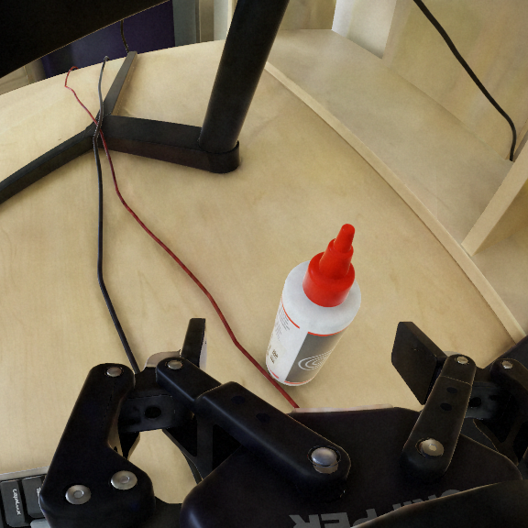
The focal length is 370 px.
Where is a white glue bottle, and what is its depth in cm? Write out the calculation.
Pixel: (294, 346)
Opposite edges: (276, 314), (340, 339)
Apparent span = √((340 − 276)² + (339 − 314)²) = 69 px
Physical span ≈ 3.8 cm
Depth = focal length × physical span / apparent span = 370 × 3.8 / 69 = 20.4 cm
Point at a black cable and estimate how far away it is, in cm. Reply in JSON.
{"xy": [135, 368], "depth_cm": 25.3}
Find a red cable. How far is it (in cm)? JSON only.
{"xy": [272, 379], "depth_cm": 25.1}
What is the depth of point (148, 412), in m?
0.104
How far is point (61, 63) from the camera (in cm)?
128.7
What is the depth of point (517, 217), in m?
0.289
